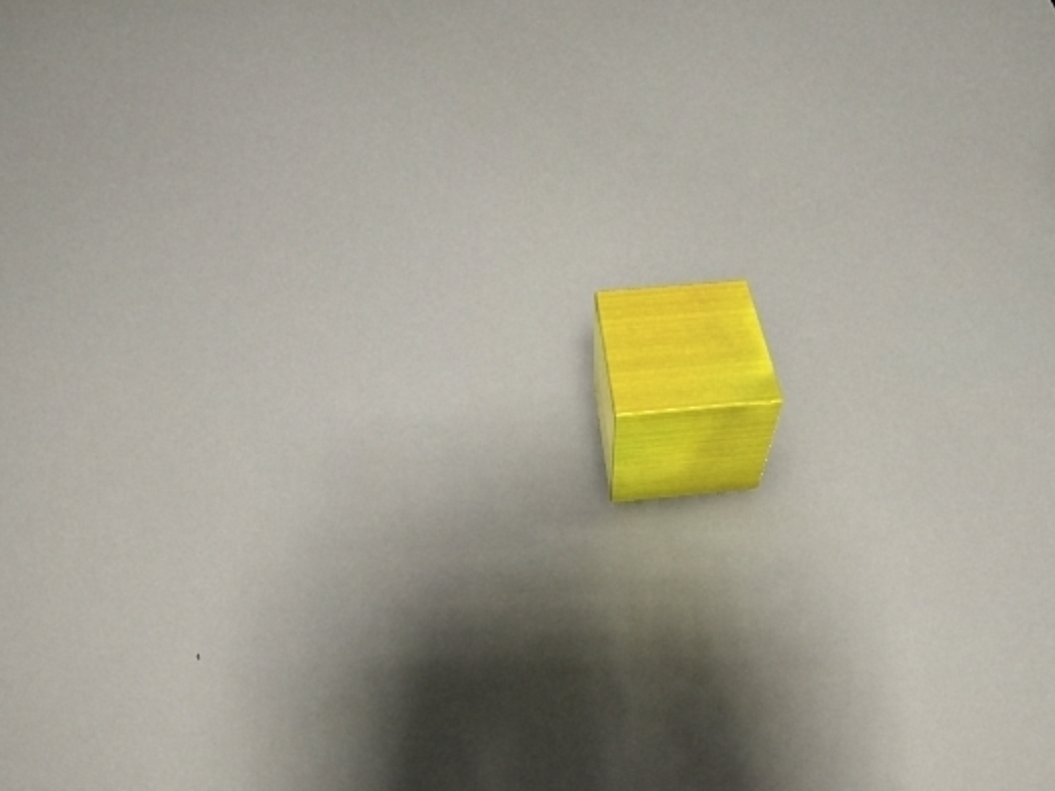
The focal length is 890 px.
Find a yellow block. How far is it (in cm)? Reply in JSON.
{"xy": [673, 425], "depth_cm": 26.4}
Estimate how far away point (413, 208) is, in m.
0.386
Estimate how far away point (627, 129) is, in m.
0.422
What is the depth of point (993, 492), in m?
0.301
